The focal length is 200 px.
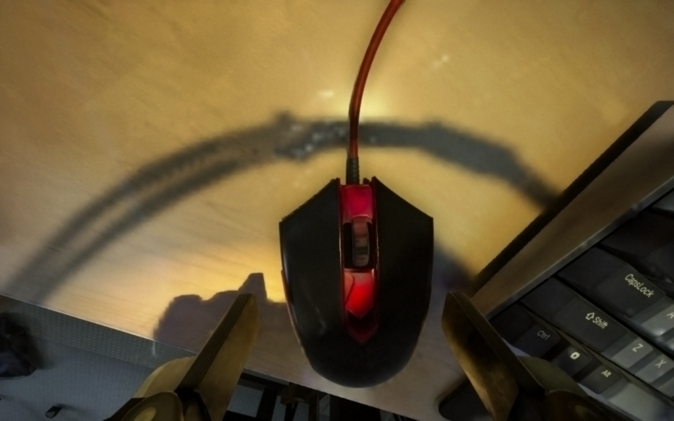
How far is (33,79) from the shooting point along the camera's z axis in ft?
0.268

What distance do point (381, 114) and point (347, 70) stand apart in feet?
0.074

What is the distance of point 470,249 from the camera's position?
0.109 m

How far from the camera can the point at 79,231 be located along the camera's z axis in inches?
4.11

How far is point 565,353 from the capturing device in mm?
92

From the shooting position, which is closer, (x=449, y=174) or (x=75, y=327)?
(x=449, y=174)

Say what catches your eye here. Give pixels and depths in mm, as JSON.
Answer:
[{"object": "mouse cable", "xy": [353, 129], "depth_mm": 80}, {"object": "black mouse", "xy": [369, 300], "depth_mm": 76}]

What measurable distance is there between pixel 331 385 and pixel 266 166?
163 millimetres

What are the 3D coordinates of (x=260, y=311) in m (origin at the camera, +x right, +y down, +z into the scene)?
(-0.048, 0.063, 0.123)

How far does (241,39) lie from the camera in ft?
0.254

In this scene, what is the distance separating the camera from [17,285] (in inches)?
4.57

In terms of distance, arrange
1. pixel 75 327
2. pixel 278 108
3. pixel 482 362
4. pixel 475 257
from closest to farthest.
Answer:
pixel 482 362
pixel 278 108
pixel 475 257
pixel 75 327

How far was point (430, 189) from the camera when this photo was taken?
97mm

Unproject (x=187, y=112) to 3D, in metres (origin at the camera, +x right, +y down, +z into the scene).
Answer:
(-0.065, -0.043, 0.086)

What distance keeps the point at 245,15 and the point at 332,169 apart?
2.61 inches

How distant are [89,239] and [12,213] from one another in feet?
0.121

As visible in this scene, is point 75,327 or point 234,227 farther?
point 75,327

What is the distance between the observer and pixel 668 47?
78 mm
